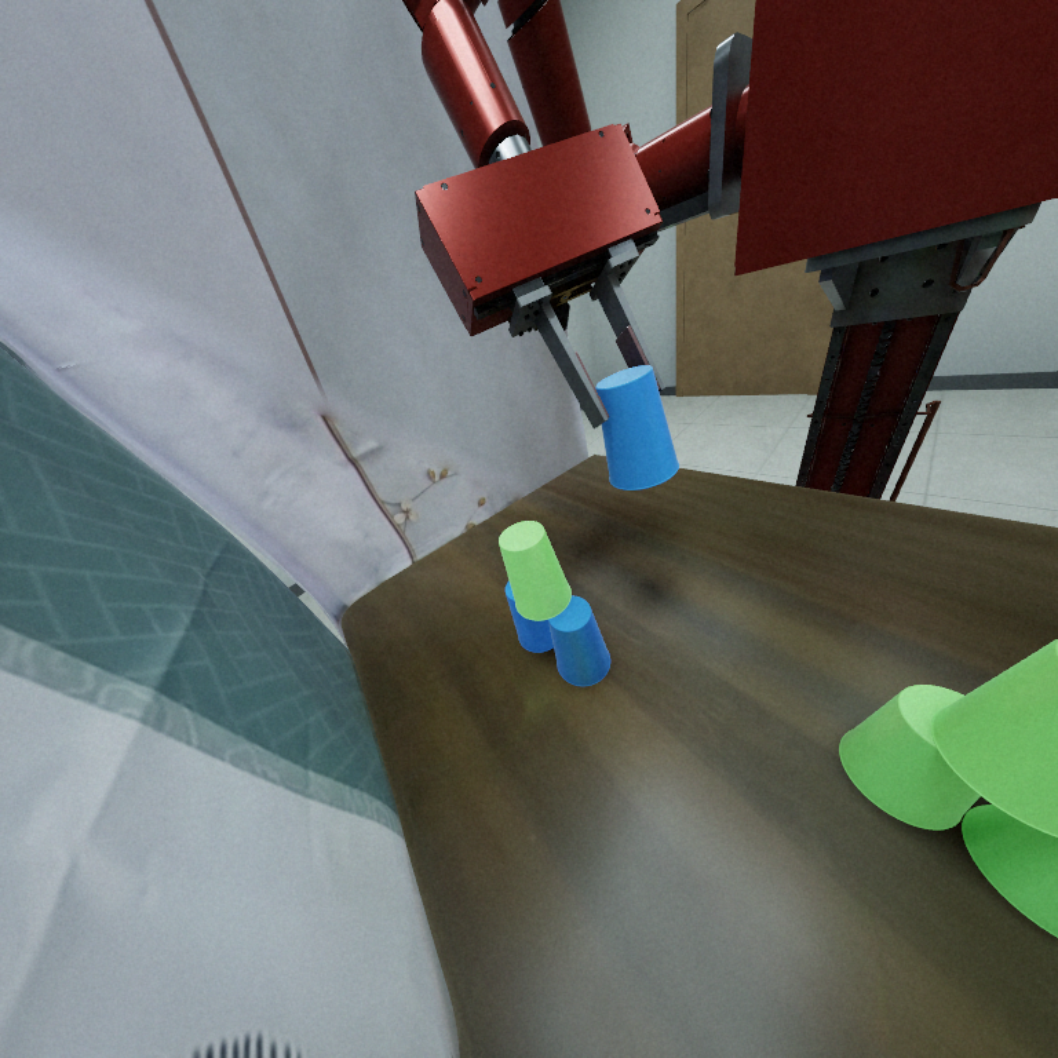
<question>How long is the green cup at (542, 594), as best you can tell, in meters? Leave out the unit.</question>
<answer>0.095</answer>
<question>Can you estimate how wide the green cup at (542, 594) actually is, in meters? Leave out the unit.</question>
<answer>0.048</answer>
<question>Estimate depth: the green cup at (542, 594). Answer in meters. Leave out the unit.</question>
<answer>0.294</answer>
